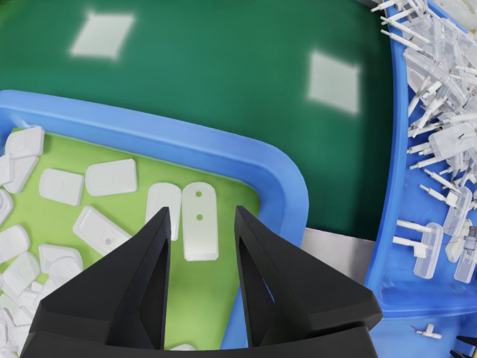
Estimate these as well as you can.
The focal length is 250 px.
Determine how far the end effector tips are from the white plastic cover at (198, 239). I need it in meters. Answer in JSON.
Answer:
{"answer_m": 0.038}
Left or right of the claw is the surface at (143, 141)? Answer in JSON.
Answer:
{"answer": "left"}
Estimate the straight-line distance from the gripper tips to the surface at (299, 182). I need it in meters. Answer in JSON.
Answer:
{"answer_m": 0.061}
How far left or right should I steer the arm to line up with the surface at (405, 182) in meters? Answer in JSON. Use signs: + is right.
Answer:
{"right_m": 0.173}
